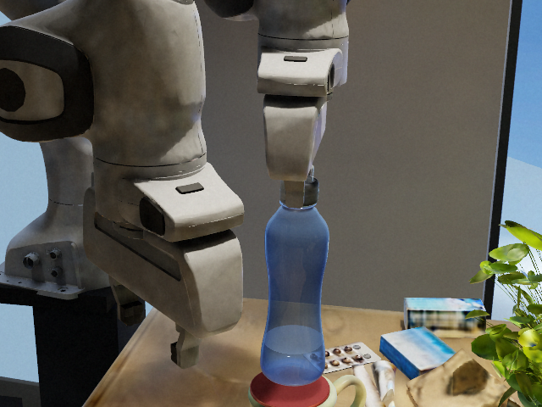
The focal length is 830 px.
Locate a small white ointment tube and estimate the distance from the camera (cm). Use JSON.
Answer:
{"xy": [384, 379], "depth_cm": 107.8}

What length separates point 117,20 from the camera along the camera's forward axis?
0.58 meters

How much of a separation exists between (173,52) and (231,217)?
125 mm

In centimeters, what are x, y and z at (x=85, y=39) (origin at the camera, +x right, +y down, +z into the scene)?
(-13.3, -11.8, 59.4)

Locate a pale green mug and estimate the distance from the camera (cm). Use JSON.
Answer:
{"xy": [334, 391], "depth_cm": 92.4}

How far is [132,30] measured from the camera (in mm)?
579

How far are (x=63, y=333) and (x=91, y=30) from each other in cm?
83.0

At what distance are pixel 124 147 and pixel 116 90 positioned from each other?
0.04 metres

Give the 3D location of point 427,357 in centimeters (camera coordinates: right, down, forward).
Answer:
(20.9, 20.5, 110.3)

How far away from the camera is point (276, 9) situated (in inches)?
30.09

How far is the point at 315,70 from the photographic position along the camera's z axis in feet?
2.40

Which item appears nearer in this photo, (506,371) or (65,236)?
(506,371)

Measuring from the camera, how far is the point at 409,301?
48.57 inches

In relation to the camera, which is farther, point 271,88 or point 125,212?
point 271,88

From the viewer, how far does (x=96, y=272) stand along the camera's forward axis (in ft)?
4.25

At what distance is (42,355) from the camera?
1.34m

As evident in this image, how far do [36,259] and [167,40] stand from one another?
2.583ft

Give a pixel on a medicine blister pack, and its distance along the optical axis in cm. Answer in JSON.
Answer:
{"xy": [337, 361], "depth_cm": 113.1}

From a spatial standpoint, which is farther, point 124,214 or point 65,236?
point 65,236

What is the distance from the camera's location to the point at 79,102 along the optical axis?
1.963ft

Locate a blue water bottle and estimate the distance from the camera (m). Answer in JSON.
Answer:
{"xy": [292, 247], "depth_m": 0.837}
